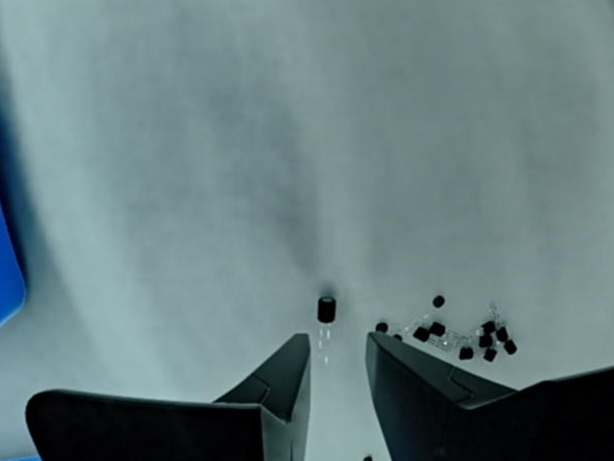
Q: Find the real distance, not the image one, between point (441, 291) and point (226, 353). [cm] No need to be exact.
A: About 8cm.
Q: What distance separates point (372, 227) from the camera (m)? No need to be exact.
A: 0.13m from the camera.
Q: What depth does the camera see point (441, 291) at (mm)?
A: Close to 134mm.
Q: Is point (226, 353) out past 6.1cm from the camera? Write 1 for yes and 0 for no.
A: 1
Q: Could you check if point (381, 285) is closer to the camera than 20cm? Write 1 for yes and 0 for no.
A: 1
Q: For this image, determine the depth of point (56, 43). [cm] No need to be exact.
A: It's 11cm away.
